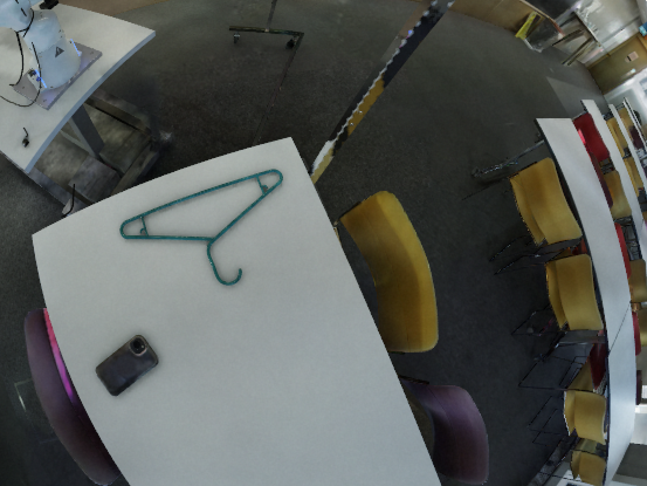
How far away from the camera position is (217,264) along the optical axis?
0.638 m

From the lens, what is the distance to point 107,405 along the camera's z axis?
1.565ft

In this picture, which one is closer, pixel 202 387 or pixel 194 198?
pixel 202 387

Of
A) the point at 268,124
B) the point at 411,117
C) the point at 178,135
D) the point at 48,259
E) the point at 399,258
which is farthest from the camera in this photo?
the point at 411,117

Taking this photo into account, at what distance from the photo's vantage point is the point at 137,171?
1.149 m

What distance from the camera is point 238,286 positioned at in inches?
25.25

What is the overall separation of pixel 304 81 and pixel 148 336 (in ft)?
5.718

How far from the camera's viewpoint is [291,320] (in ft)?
2.169

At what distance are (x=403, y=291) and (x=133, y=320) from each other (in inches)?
29.16

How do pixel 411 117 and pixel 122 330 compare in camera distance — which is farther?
pixel 411 117

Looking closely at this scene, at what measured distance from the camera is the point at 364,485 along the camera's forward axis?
608mm

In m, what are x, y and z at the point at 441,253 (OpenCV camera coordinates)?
(0.733, 0.062, 1.752)

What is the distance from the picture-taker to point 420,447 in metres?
0.679

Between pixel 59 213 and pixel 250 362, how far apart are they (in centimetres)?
137.3

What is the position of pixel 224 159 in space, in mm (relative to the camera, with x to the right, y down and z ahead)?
(-247, -208, 697)

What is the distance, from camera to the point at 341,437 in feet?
2.055

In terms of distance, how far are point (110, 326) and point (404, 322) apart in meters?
0.793
